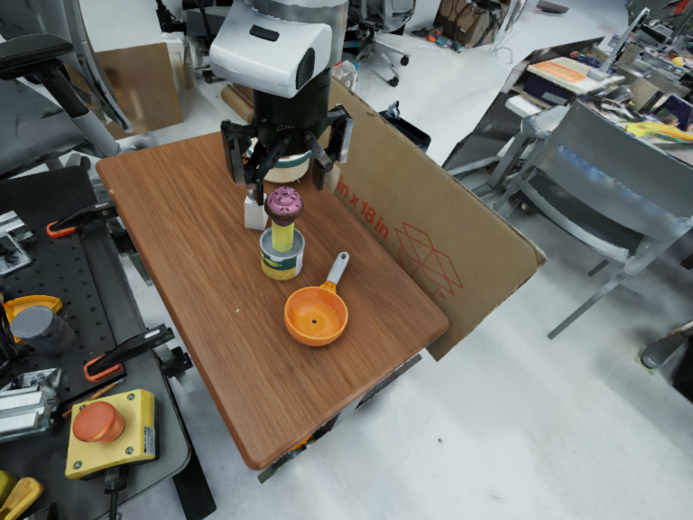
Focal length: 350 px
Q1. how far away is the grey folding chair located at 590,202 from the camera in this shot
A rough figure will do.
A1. around 1.11 m

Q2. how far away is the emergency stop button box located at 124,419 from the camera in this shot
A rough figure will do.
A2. around 0.38 m

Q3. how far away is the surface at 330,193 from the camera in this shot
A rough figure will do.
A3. around 0.68 m

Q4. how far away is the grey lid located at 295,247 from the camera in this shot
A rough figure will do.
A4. around 0.52 m

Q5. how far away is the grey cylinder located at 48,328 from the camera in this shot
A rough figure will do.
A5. around 0.42 m

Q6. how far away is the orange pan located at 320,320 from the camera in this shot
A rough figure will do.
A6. around 0.51 m

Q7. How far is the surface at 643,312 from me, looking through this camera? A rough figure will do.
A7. around 1.65 m

